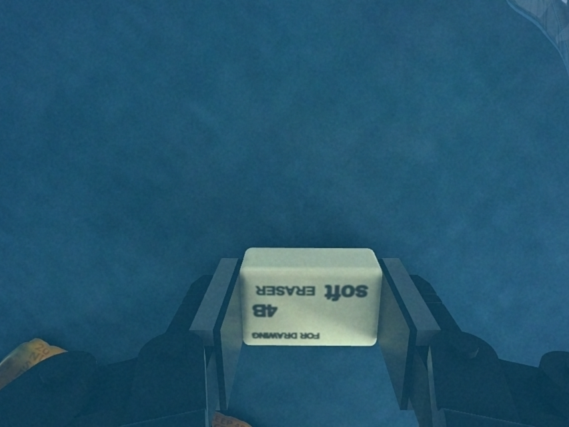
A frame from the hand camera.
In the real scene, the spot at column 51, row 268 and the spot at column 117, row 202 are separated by 3.8 centimetres, point to point.
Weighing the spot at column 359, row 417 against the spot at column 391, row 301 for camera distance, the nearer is the spot at column 391, row 301.
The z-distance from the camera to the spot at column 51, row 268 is 13.9 centimetres.
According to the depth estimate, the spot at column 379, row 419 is 15.5 centimetres from the camera.
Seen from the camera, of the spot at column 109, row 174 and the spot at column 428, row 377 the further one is the spot at column 109, row 174.
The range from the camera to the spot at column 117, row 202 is 13.0 centimetres.
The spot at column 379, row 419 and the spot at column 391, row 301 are 9.0 centimetres apart.
